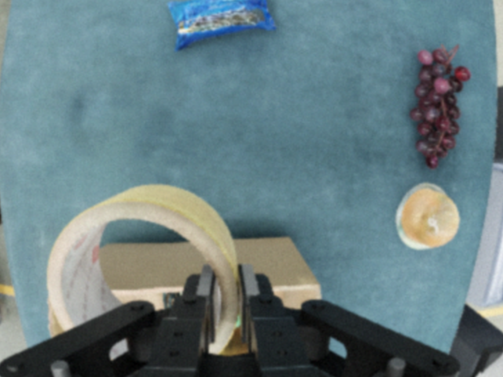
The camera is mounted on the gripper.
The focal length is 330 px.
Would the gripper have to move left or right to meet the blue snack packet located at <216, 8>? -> left
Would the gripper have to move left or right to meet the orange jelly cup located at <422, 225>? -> right
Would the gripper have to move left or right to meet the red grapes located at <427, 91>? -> right
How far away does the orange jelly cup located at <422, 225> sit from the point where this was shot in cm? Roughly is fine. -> 37
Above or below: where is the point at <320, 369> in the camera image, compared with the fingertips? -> below
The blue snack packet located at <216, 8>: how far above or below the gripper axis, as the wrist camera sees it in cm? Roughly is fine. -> up: 22
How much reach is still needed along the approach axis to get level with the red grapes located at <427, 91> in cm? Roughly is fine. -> 22
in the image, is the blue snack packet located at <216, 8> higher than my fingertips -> yes
